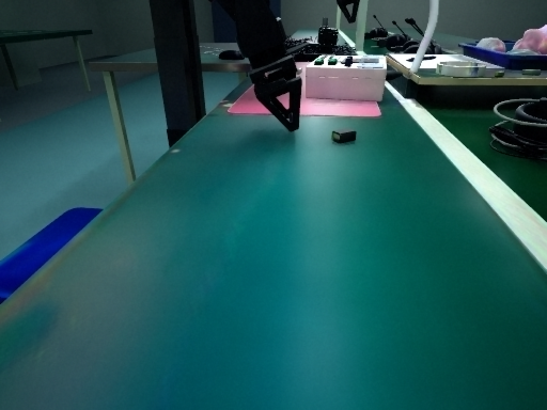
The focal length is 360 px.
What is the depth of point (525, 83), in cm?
70.7
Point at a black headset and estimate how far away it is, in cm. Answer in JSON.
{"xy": [532, 130], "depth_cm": 51.8}
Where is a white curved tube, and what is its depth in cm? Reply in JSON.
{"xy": [421, 52], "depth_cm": 75.9}
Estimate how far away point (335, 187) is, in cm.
41.8
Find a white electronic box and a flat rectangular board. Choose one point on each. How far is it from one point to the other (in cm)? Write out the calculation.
White electronic box: pixel (363, 77), depth ≈ 77.5 cm
Flat rectangular board: pixel (491, 80), depth ≈ 71.0 cm
Gap across the image ≈ 24.1 cm
Depth gap = 77.5 - 71.0 = 6.5 cm
Distance = √(gap across the image² + depth gap²) = √(24.1² + 6.5²) = 25.0 cm
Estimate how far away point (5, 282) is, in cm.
66.6
